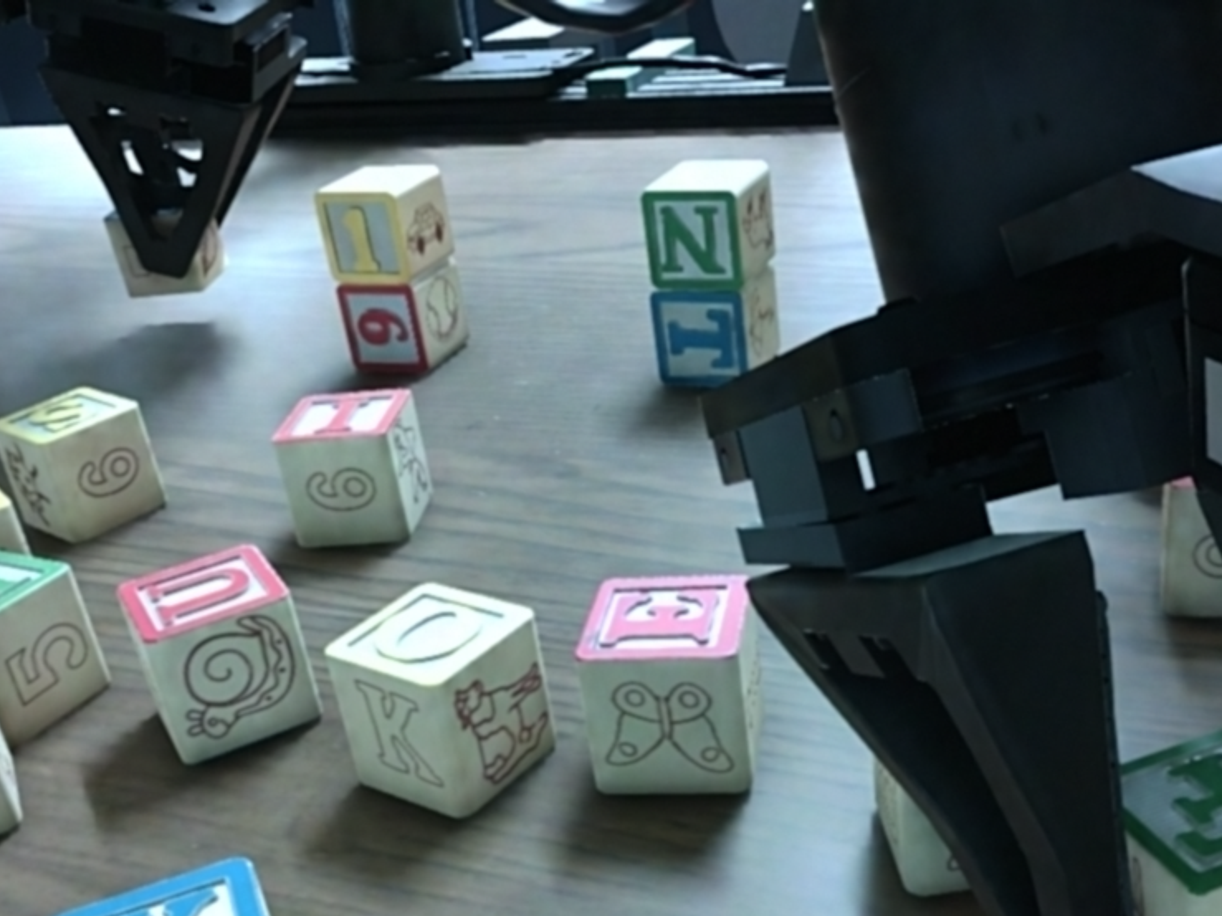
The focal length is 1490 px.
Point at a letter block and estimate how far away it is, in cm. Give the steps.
Position in the image: (665, 710)
Opposite edges: (665, 577), (672, 793)
Apparent size = √((672 - 665)² + (793 - 577)²) = 216 px
Real size ≈ 4.2 cm
Depth = focal length · real size / apparent size = 1490 · 4.2 / 216 = 29.0 cm
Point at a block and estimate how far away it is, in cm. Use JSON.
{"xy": [472, 706], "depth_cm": 27.4}
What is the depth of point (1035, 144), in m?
0.18
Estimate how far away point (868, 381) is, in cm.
16.3
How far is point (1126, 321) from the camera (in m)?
0.17
